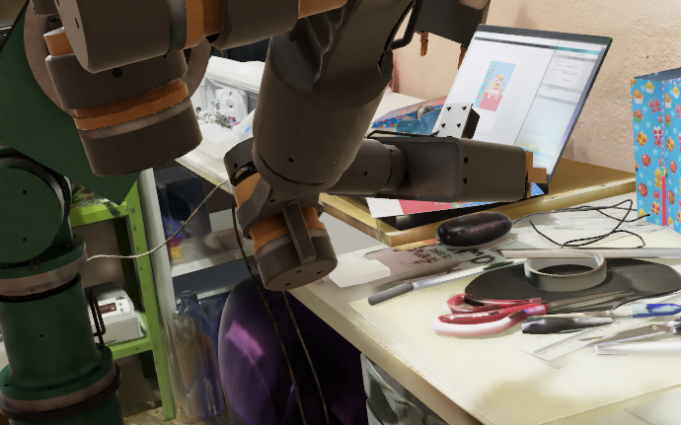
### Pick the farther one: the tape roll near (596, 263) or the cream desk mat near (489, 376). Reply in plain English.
Given the tape roll near (596, 263) and the cream desk mat near (489, 376), the farther one from the lens is the tape roll.

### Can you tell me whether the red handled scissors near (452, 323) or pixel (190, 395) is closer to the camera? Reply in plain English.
Checking the red handled scissors near (452, 323) against pixel (190, 395), the one with less depth is the red handled scissors near (452, 323).

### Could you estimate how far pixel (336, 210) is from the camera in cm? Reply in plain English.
Pixel (336, 210) is at a depth of 142.6cm.

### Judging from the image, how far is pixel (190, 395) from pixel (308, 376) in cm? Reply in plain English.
The real-world distance between pixel (190, 395) and pixel (308, 376) is approximately 58.1cm.

